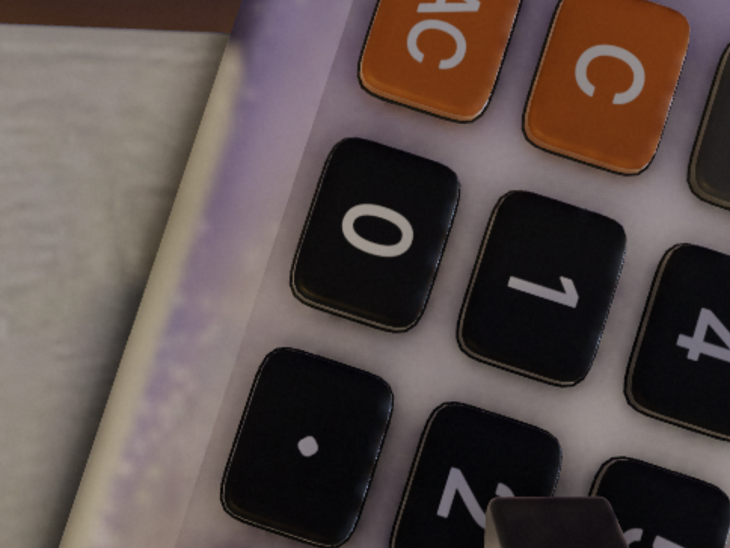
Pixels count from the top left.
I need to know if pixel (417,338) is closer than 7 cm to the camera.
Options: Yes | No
No
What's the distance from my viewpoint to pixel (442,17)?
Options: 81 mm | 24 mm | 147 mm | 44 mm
147 mm
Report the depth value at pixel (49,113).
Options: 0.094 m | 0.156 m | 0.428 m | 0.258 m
0.156 m
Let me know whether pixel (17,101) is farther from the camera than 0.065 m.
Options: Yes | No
Yes
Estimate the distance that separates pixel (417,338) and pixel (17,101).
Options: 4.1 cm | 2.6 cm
4.1 cm
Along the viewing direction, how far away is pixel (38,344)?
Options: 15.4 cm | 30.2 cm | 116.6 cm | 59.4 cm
15.4 cm
